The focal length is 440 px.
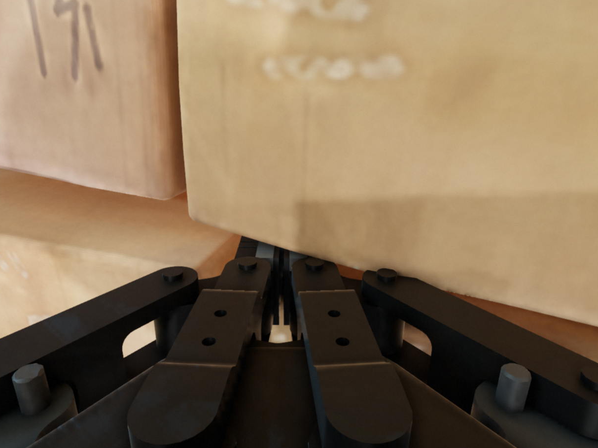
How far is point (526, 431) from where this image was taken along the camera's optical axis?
7.6 cm

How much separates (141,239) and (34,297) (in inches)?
2.16

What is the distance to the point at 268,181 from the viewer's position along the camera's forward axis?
11.4 cm

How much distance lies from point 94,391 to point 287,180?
6.4 cm

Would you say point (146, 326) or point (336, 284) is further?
point (146, 326)

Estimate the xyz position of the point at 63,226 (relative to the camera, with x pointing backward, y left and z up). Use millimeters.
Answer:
(-188, 100, -1)

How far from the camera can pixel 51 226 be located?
188 millimetres

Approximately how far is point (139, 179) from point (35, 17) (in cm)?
5.4

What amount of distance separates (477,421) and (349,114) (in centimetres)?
6.5

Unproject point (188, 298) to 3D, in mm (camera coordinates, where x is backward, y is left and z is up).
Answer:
(-108, 27, -18)

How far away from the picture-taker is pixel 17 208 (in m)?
0.206

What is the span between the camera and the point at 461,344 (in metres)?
0.090

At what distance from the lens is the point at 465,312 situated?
97mm

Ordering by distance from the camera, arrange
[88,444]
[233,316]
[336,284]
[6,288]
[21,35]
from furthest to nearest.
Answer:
[6,288] > [21,35] > [336,284] > [233,316] > [88,444]

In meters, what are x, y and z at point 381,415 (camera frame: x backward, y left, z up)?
(-0.059, -0.011, -0.026)

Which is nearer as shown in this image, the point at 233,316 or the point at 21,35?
the point at 233,316

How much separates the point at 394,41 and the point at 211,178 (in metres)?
0.059

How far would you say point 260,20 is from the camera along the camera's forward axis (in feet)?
0.323

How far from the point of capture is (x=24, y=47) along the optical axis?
0.438 feet

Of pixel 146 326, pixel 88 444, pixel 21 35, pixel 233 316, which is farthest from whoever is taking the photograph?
pixel 146 326

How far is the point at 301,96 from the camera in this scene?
0.101 metres

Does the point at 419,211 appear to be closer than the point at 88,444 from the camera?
No

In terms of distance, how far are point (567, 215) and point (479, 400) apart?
4.4 centimetres
